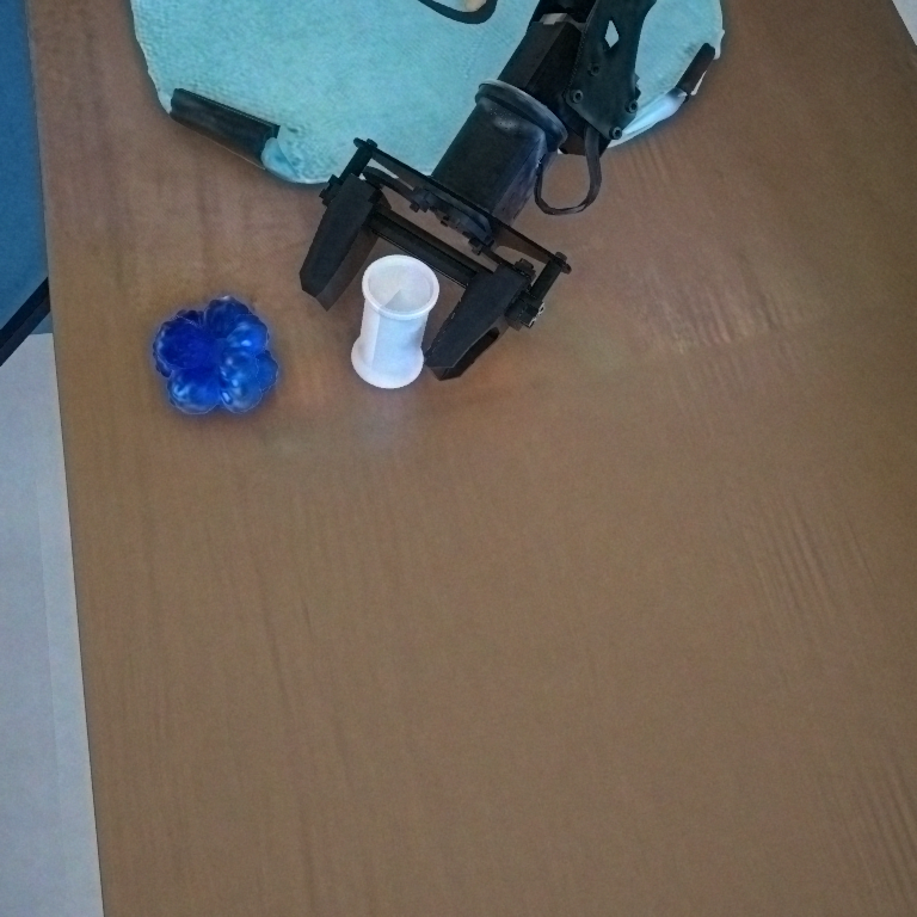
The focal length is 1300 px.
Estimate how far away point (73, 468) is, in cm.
48.6
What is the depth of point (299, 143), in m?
0.578
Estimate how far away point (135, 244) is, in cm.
54.2
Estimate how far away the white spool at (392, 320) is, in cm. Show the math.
Real size ≈ 2.4 cm
Edges: (363, 314), (425, 328)
Size in the image = sqrt((425 - 363)^2 + (328 - 314)^2) = 64 px
Depth = focal length * real size / size in the image = 1300 * 2.4 / 64 = 48.8 cm
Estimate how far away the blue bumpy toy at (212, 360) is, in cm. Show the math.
Real size ≈ 4.2 cm
Edges: (163, 376), (267, 343)
Size in the image = sqrt((267 - 163)^2 + (376 - 343)^2) = 109 px
Depth = focal length * real size / size in the image = 1300 * 4.2 / 109 = 50.1 cm
